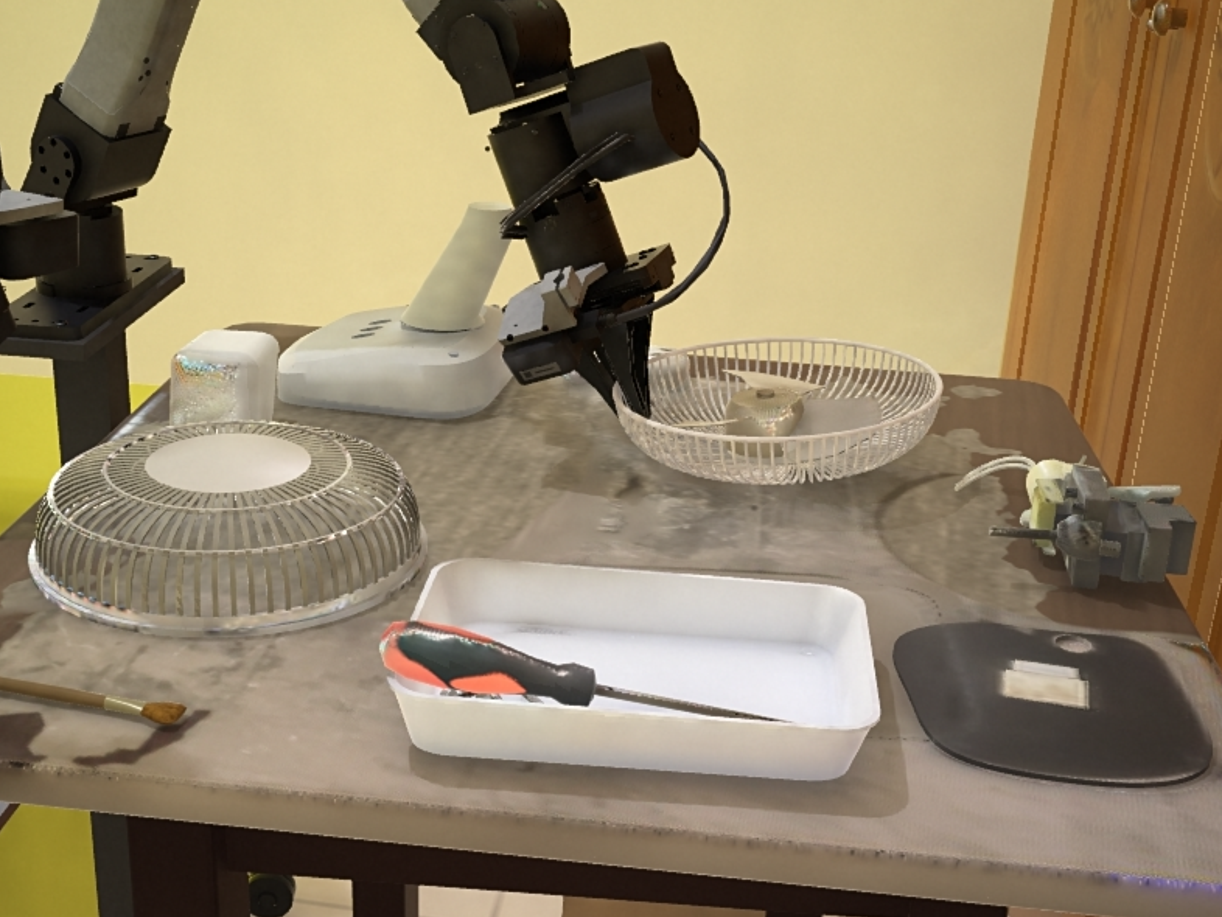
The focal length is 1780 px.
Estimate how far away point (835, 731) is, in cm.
75.0
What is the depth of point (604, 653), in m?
0.88
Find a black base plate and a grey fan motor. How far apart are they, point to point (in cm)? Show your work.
Black base plate: at (1145, 735), depth: about 82.0 cm
Grey fan motor: at (1054, 515), depth: about 99.1 cm
Gap across the image: about 10.0 cm
Depth gap = 99.1 - 82.0 = 17.1 cm
Distance = sqrt(gap across the image^2 + depth gap^2) = sqrt(10.0^2 + 17.1^2) = 19.8 cm
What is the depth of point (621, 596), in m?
0.89
